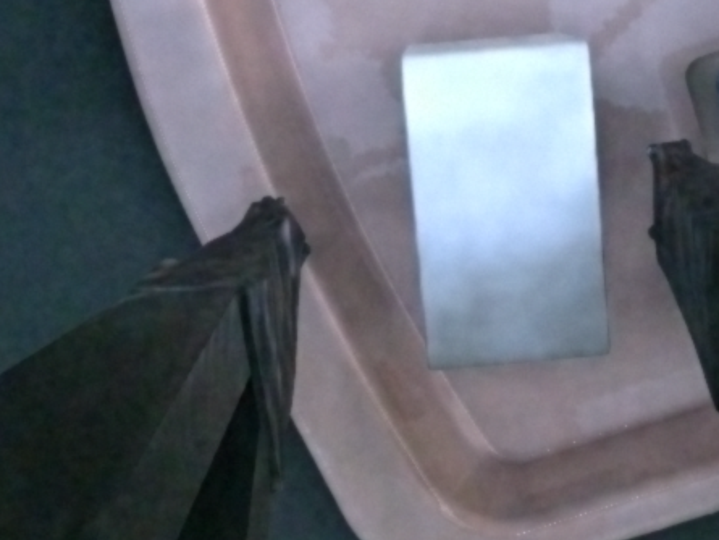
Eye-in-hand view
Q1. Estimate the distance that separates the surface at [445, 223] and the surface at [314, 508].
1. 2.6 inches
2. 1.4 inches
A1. 1

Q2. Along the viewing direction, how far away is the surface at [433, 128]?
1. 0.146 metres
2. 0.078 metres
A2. 1

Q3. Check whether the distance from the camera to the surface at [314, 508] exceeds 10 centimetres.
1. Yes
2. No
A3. 1

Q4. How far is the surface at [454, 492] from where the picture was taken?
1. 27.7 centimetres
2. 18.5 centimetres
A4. 2

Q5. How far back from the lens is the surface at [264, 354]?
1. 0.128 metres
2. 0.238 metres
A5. 1

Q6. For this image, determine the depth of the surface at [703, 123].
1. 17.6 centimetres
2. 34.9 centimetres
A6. 1

